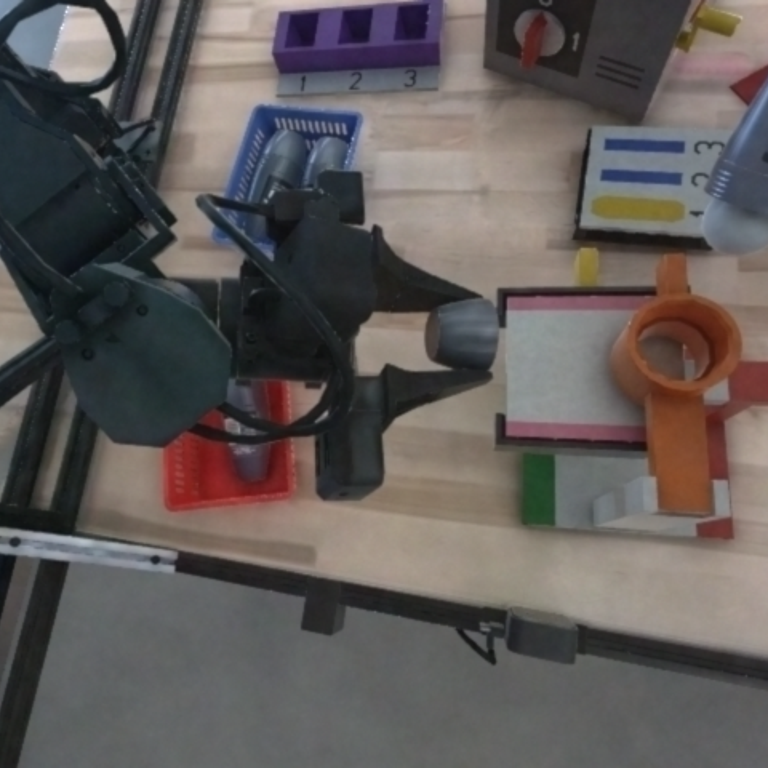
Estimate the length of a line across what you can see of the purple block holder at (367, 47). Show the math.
Real size ≈ 17.8 cm
Endpoints: (272, 52), (442, 44)
Apparent size = sqrt((442 - 272)^2 + (52 - 44)^2) = 170 px
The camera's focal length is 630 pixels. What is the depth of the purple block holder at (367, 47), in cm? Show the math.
Depth = focal length * real size / apparent size = 630 * 17.8 / 170 = 66.0 cm
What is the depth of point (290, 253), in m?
0.301
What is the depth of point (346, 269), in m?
0.282
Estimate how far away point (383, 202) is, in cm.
63.2
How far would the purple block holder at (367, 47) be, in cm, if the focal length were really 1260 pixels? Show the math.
Depth = focal length * real size / apparent size = 1260 * 17.8 / 170 = 131.9 cm
